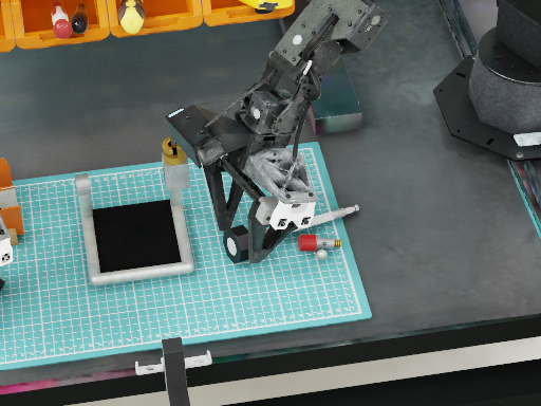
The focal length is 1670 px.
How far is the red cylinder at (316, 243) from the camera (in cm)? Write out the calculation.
Real size ≈ 4.8 cm
Opposite edges: (297, 243), (341, 243)
Size in pixels = 341 - 297 = 44 px
Depth = focal length · real size / size in pixels = 1670 · 4.8 / 44 = 182.2 cm
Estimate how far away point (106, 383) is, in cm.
168.8
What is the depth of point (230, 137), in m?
1.67
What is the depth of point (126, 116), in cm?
201.2
